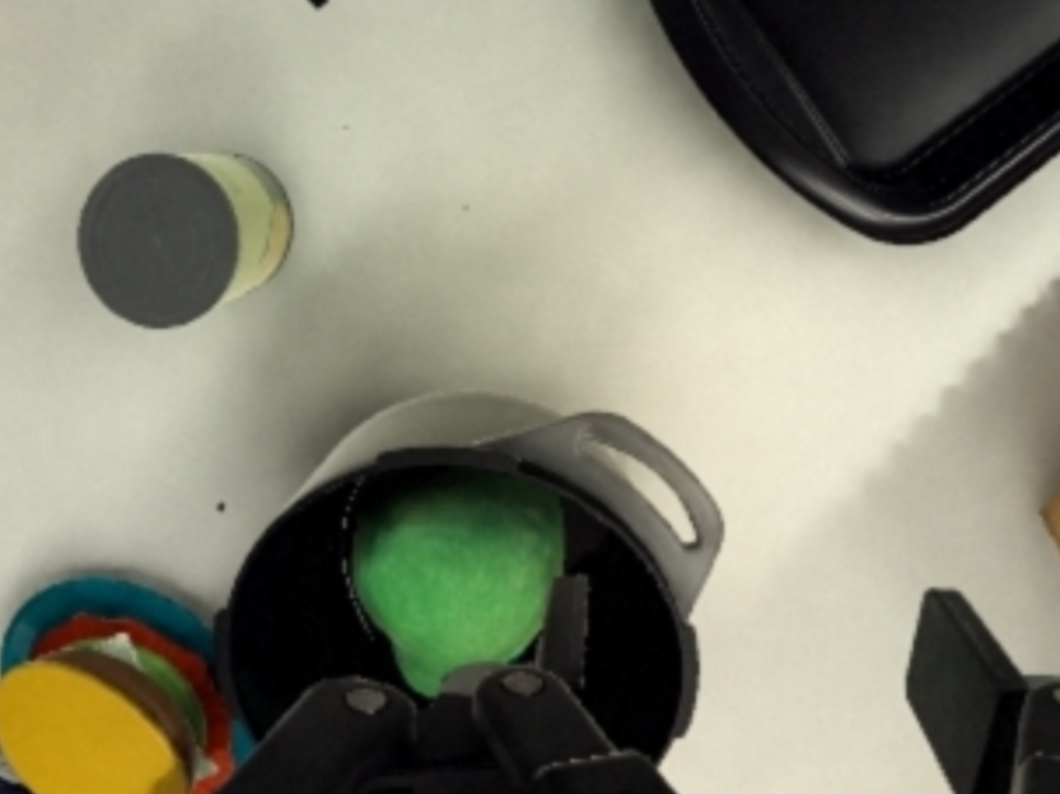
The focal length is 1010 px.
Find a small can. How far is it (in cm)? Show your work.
Pixel: (169, 274)
Edge pixels: (185, 153), (185, 325)
Span in the image = 325 − 153 = 172 px
Actual span ≈ 4.2 cm
Depth = focal length × actual span ÷ span in the image = 1010 × 4.2 ÷ 172 = 24.7 cm
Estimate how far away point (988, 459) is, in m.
0.318
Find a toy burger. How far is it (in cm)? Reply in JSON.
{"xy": [106, 750], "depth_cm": 26.9}
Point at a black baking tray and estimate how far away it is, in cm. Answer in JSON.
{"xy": [893, 5], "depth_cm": 29.1}
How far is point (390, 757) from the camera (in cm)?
10.6
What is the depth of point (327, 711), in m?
0.108
